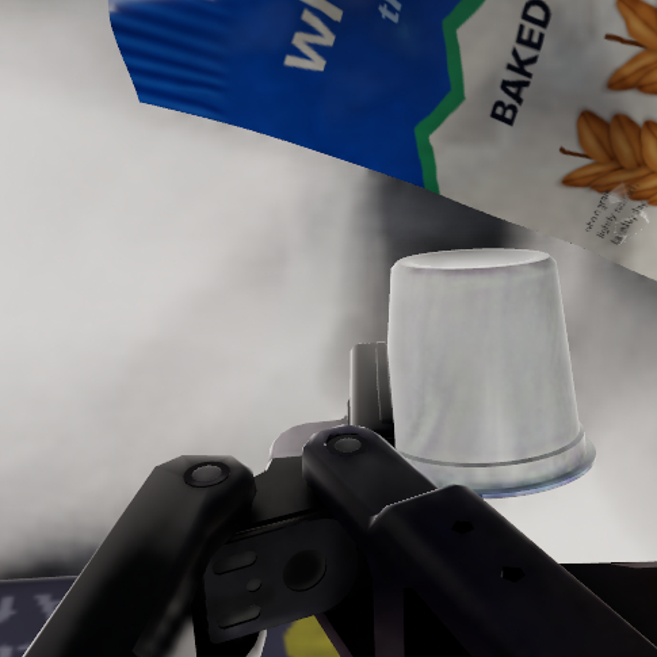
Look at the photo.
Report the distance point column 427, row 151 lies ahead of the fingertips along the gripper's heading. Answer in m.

~0.007 m.

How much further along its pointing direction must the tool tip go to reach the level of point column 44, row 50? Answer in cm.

~2.8 cm.

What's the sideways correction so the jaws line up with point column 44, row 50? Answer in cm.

Left 9.9 cm.

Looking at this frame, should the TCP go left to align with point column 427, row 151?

Yep.

